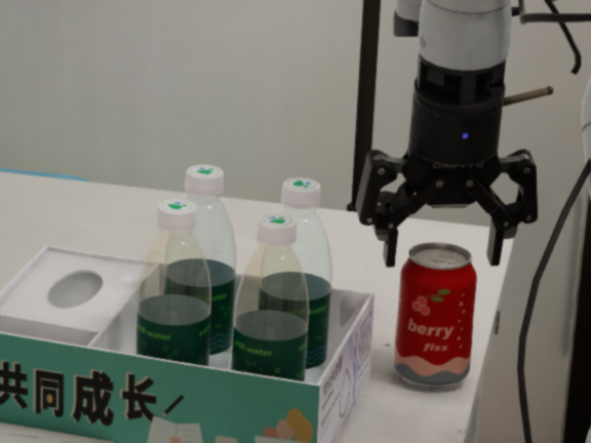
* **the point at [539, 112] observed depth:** 3.12 metres
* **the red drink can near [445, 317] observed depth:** 2.37 metres
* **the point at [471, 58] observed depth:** 2.25 metres
